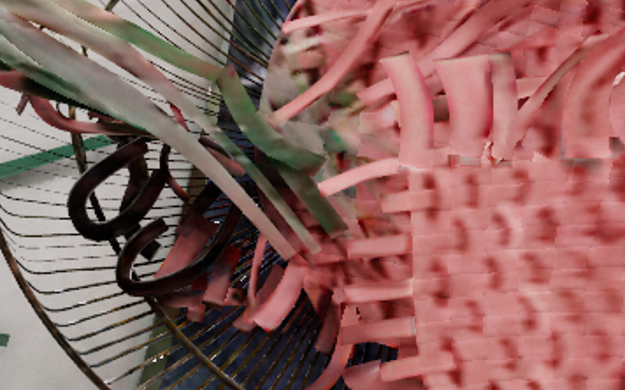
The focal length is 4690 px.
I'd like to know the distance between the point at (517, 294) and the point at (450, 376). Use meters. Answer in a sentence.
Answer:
The direct distance between the point at (517, 294) and the point at (450, 376) works out to 0.05 meters.
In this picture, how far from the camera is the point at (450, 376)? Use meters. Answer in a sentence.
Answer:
The point at (450, 376) has a depth from the camera of 2.24 meters.
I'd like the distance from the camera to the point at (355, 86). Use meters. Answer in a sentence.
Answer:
The depth of the point at (355, 86) is 2.38 meters.
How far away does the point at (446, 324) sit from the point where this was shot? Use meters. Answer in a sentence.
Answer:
The point at (446, 324) appears at a camera distance of 2.25 meters.
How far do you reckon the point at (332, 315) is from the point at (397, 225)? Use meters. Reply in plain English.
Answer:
Straight-line distance, the point at (332, 315) to the point at (397, 225): 0.06 meters.
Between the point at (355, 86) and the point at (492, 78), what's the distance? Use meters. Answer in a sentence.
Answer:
The point at (355, 86) and the point at (492, 78) sit about 0.11 meters from each other.
